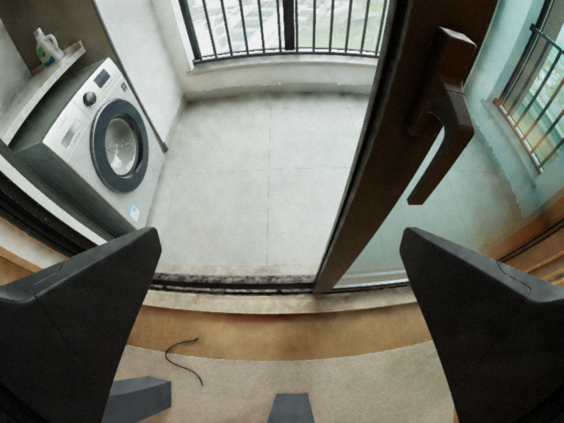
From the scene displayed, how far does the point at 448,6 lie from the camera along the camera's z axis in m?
0.11

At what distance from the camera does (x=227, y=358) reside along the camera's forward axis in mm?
974

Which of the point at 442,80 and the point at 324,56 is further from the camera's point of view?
the point at 324,56

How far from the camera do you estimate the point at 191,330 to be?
3.408 feet

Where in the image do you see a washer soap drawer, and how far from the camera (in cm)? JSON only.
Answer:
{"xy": [59, 146], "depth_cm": 61.6}

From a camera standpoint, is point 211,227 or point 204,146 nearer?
point 211,227

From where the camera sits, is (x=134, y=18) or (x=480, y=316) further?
(x=134, y=18)

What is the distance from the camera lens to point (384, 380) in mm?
874

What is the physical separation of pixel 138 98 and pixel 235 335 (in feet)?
4.60

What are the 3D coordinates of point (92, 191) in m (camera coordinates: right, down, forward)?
(-0.817, -0.087, 0.832)

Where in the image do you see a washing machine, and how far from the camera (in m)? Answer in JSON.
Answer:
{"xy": [116, 134], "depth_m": 0.950}

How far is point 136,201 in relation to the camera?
1.17 metres

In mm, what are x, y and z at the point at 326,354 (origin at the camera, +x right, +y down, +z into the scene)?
(201, 647, 967)

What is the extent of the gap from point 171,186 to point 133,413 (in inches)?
50.02

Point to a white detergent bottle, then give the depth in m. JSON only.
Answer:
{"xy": [53, 58], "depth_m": 0.703}

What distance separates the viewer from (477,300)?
0.138 ft

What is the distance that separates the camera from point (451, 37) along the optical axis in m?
0.12

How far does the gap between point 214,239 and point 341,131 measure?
3.614 ft

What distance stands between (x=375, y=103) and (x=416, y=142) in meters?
0.07

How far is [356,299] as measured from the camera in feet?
3.43
